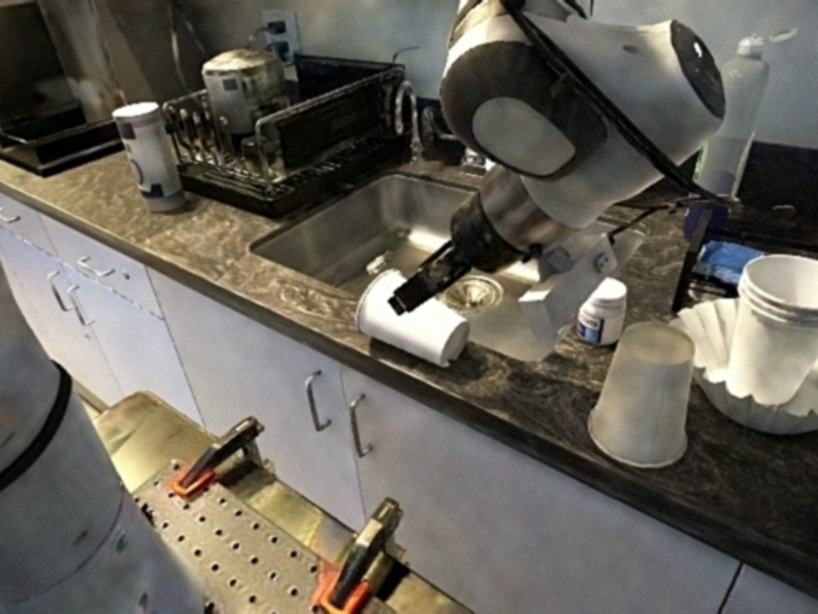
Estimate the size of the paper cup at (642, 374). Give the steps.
Physical span ≈ 13.2 cm
Edges: (634, 466), (647, 321)
Span in the image = sqrt((647 - 634)^2 + (466 - 321)^2) = 146 px
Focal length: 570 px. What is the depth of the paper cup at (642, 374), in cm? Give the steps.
Depth = focal length * physical span / span in the image = 570 * 13.2 / 146 = 51.5 cm
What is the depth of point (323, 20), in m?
1.284
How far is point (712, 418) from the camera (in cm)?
55.8
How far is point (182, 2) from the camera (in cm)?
139.7
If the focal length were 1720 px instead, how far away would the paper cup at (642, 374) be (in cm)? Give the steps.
Depth = focal length * physical span / span in the image = 1720 * 13.2 / 146 = 155.5 cm
